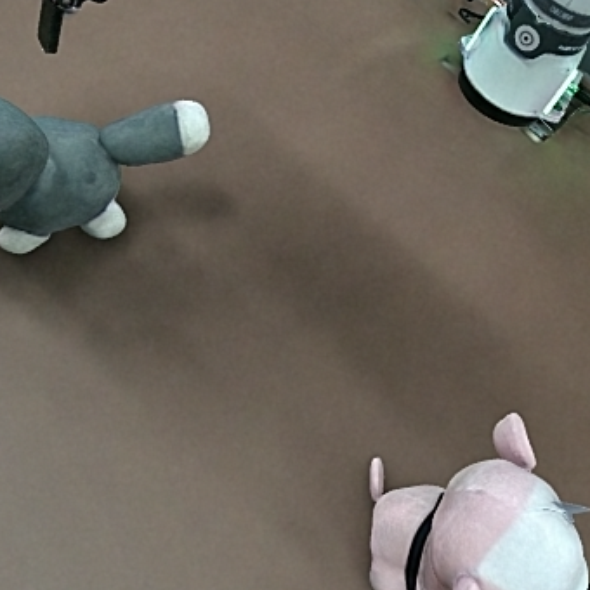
Which of these is closer to the viewer: the surface at 346,314 or the surface at 6,547?
Closer: the surface at 6,547

Which of these is closer to the viewer: the surface at 51,340 or the surface at 403,148?
Closer: the surface at 51,340

Which of these is closer to the viewer: the surface at 224,127 or the surface at 153,455?
Closer: the surface at 153,455

what is distance of the surface at 228,528 to the camera
(Unit: centimeters)
Roughly 60.0cm from the viewpoint.

Distance from the surface at 224,127 to the surface at 403,148 (centimeters)?
It's about 22.8cm.

